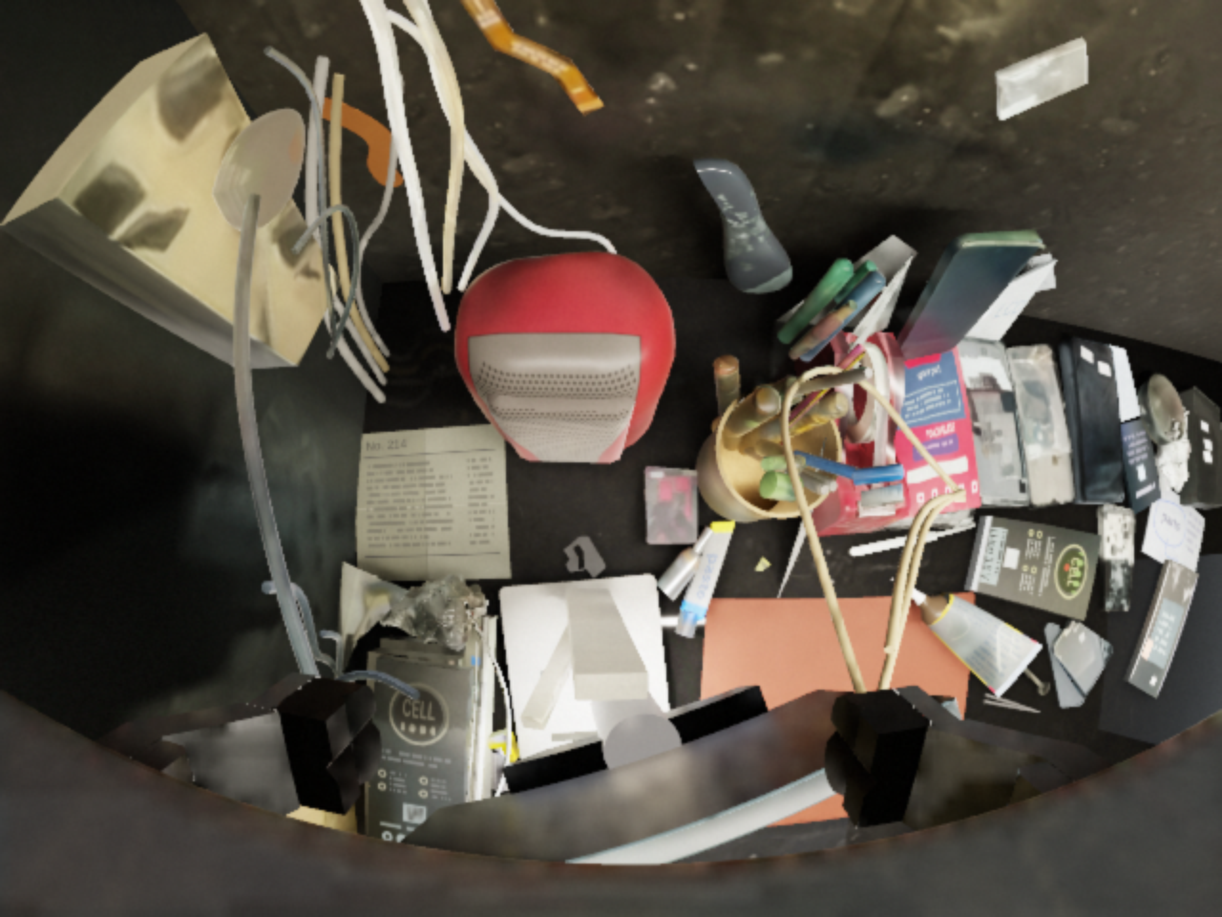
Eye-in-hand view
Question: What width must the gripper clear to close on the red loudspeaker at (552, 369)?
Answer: The red loudspeaker at (552, 369): about 12 cm.

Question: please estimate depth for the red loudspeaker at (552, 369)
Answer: 29 cm or so.

